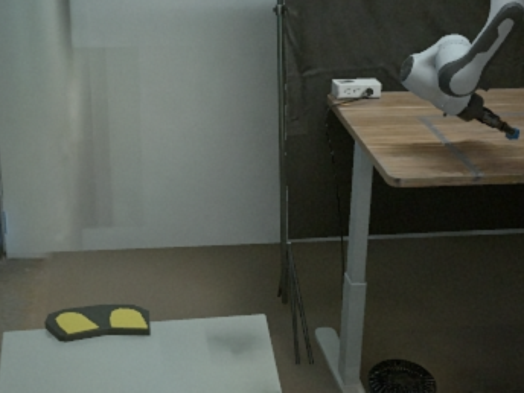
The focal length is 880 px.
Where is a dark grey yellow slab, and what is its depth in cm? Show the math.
Pixel: (108, 314)
Edge pixels: (45, 326), (149, 318)
Apparent size = sqrt((149 - 45)^2 + (326 - 318)^2) = 104 px
Actual size ≈ 29.4 cm
Distance from the camera = focal length * actual size / apparent size = 880 * 29.4 / 104 = 248.8 cm
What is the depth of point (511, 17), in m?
1.989
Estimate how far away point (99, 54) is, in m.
3.435
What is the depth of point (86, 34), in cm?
340.3
